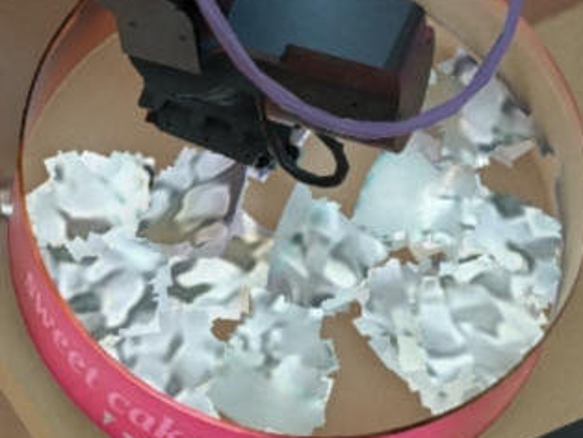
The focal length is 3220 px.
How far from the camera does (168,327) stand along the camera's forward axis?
5.084ft

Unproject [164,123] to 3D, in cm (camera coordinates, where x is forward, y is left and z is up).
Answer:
(148.7, 5.9, 4.4)

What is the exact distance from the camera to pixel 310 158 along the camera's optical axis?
1611 millimetres

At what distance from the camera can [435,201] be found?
5.200 feet

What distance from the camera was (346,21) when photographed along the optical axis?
1344mm

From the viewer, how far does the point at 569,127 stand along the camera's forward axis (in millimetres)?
1569

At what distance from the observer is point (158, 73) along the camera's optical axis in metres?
1.38

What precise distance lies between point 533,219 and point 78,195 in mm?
227

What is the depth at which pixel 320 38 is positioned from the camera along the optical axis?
4.398 feet

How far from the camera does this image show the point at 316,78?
135.7 cm

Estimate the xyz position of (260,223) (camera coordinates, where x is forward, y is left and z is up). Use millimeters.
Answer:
(1593, 15, -2)

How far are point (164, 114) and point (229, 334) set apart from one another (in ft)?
0.42

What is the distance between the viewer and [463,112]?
5.279 feet

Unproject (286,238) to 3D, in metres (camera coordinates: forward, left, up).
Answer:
(1.567, 0.002, -0.009)
